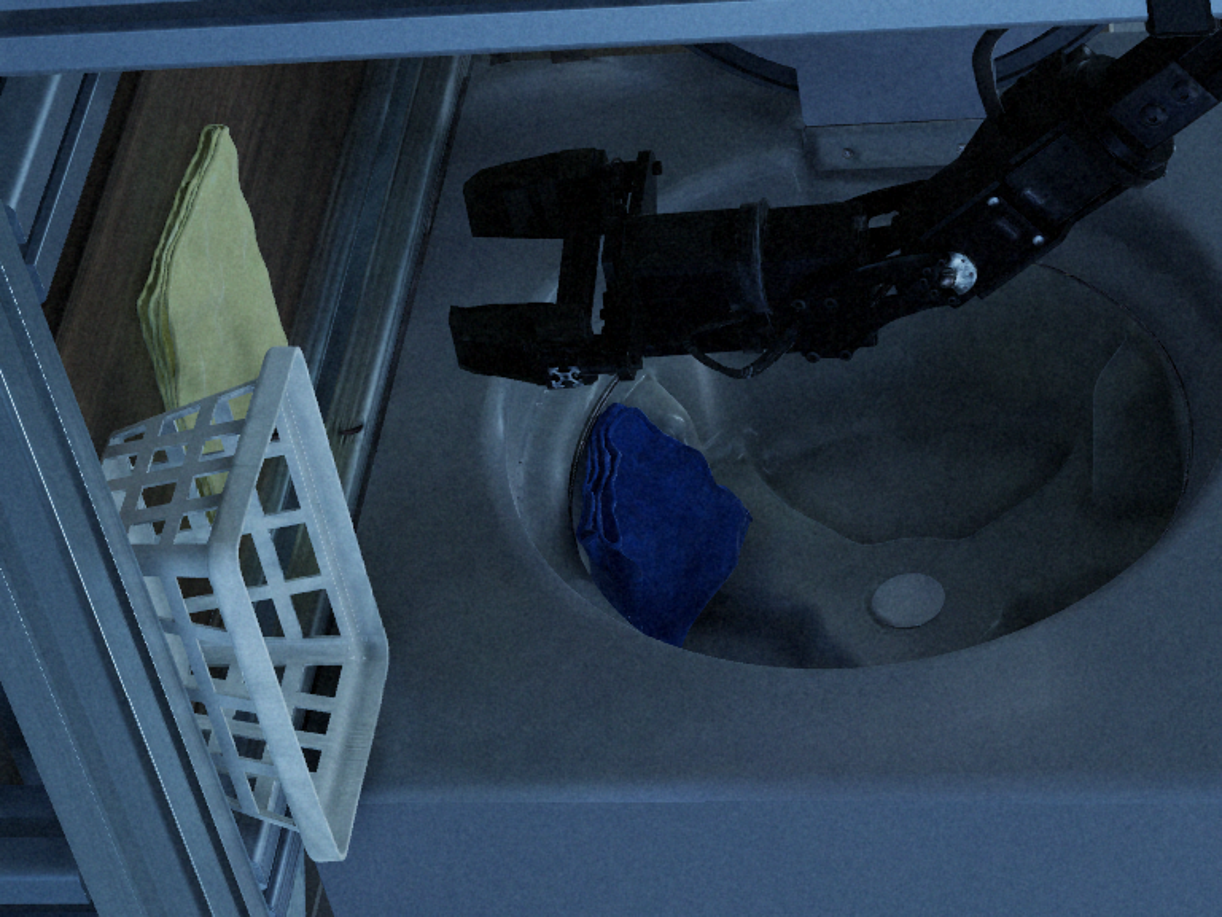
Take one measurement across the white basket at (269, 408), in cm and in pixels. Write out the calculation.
Actual size ~ 16.0 cm
Opposite edges: (198, 399), (348, 849)
Size in pixels = sqrt((348 - 198)**2 + (849 - 399)**2) = 474 px
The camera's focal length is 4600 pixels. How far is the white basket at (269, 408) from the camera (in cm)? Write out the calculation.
Depth = focal length * actual size / size in pixels = 4600 * 16.0 / 474 = 155.3 cm
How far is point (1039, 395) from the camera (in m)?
1.77
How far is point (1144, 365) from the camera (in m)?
1.68
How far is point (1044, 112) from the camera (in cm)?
151.5
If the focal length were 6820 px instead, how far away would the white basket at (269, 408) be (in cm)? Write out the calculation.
Depth = focal length * actual size / size in pixels = 6820 * 16.0 / 474 = 230.2 cm
